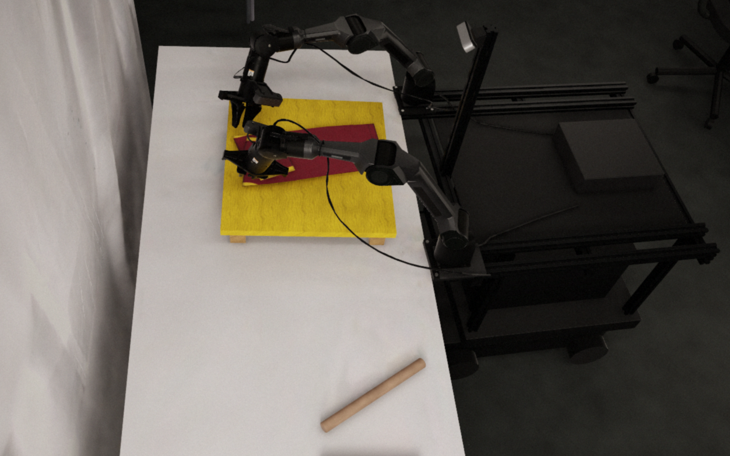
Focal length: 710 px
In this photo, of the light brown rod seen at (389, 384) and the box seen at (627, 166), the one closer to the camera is the light brown rod.
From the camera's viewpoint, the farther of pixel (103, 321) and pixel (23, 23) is pixel (103, 321).
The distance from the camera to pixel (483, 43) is 1.70 m.
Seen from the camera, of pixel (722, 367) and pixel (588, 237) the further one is pixel (722, 367).
